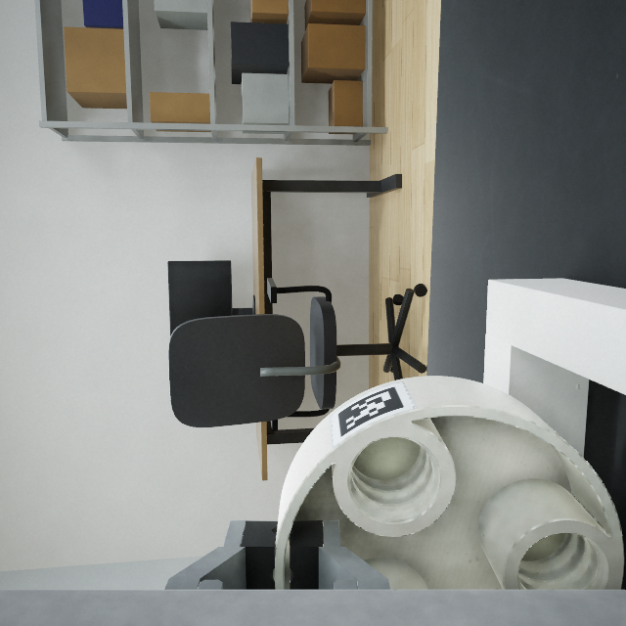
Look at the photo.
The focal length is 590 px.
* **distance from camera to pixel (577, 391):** 20.1 cm.
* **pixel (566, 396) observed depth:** 20.1 cm.
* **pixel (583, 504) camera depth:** 18.2 cm.
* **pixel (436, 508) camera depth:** 16.4 cm.
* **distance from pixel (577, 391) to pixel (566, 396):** 0.4 cm.
